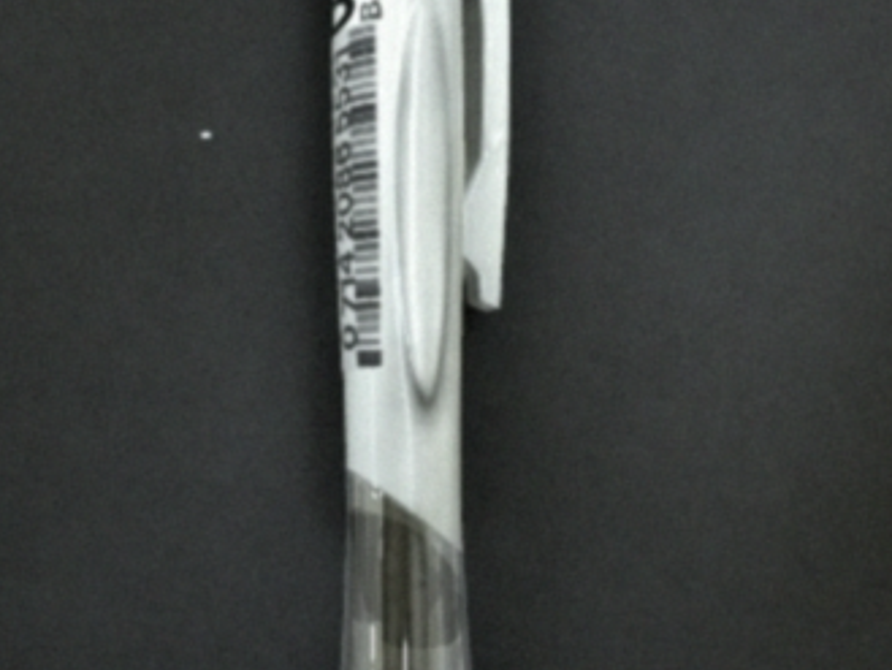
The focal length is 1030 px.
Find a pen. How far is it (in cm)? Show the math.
Pixel: (397, 343)
Opposite edges: (338, 288), (500, 288)
Size in pixels = 500 − 338 = 162 px
Physical size ≈ 1.3 cm
Distance from the camera = focal length × physical size / size in pixels = 1030 × 1.3 / 162 = 8.3 cm
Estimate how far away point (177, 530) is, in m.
0.086
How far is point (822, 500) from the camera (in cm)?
8.6
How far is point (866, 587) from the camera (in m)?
0.085
